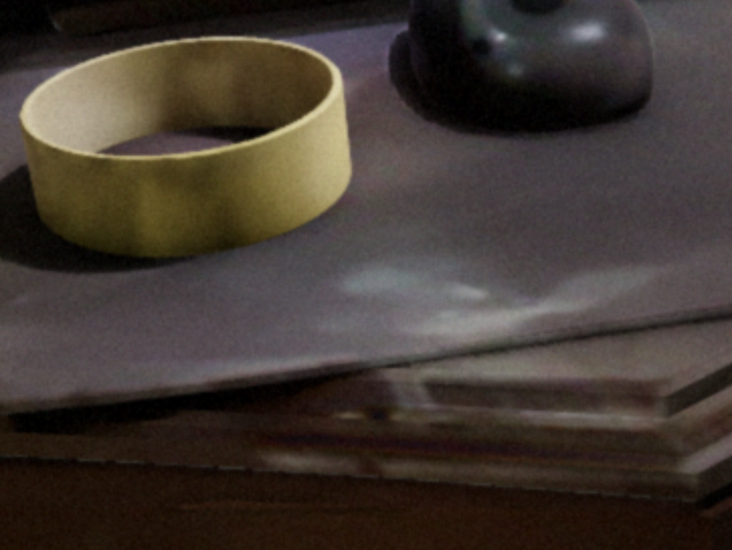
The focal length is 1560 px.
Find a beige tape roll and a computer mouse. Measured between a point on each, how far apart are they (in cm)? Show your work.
Beige tape roll: pixel (156, 94), depth ≈ 44.0 cm
Computer mouse: pixel (524, 29), depth ≈ 41.2 cm
Offset in the image plane ≈ 9.8 cm
Depth offset = 44.0 − 41.2 = 2.8 cm
Distance = √(offset in the image plane² + depth offset²) = √(9.8² + 2.8²) = 10.2 cm
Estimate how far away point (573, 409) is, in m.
0.315
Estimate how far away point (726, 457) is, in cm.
30.3
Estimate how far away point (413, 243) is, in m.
0.366
